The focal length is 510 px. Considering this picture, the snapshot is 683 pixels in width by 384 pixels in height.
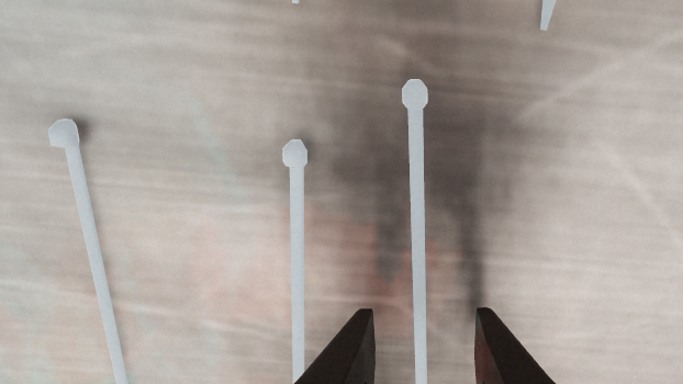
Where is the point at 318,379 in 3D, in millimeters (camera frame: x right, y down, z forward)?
(-3, 28, 79)

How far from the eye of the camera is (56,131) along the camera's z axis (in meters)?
0.10

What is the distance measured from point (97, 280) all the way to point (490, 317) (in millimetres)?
83

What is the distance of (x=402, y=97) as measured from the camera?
0.294ft

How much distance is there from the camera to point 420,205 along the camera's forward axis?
0.330ft

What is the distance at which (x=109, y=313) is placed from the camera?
12.4 centimetres

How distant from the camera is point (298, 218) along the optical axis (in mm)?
106

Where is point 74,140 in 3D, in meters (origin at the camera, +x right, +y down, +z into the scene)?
(-0.048, -0.010, 0.103)

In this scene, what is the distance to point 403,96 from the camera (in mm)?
89

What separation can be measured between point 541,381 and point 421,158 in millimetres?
44

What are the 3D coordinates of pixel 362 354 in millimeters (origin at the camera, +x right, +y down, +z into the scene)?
(5, 29, 93)

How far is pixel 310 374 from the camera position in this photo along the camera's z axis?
0.265ft

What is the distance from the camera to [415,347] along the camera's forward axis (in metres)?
0.12

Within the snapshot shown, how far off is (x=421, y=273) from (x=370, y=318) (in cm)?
1.4

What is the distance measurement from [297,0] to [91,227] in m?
0.06

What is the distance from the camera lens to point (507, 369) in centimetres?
7.7
